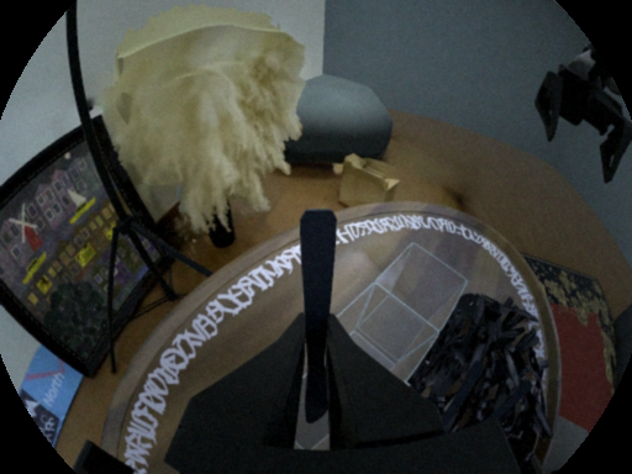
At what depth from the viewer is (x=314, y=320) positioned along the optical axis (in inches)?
4.00

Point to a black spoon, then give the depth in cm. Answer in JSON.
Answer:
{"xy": [533, 368], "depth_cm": 19.0}

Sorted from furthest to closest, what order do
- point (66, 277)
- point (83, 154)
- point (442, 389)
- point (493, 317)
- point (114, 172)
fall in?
1. point (114, 172)
2. point (83, 154)
3. point (66, 277)
4. point (493, 317)
5. point (442, 389)

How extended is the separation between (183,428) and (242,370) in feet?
0.079

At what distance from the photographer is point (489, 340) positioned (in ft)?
0.683

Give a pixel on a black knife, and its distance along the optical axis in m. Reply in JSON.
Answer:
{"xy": [324, 236], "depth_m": 0.087}

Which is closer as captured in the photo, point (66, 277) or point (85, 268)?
point (66, 277)

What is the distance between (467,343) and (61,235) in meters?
0.937

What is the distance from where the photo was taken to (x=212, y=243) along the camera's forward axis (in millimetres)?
849

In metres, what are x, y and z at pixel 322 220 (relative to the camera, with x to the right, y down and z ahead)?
(0.002, -0.006, 0.085)

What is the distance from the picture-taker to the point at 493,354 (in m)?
0.194

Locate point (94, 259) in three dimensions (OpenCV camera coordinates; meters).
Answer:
(-0.687, 0.071, 0.484)

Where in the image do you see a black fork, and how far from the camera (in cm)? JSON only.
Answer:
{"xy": [459, 353], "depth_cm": 21.6}

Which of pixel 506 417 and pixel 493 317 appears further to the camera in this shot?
pixel 493 317

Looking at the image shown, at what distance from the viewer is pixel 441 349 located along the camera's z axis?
217 mm

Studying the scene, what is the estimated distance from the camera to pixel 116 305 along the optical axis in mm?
549

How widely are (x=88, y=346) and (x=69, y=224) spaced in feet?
1.262

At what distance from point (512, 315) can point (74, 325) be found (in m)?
1.071

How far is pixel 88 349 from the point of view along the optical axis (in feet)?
1.366

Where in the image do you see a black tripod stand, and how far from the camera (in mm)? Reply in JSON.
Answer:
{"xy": [127, 225], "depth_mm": 390}

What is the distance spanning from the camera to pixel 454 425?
14.3 cm
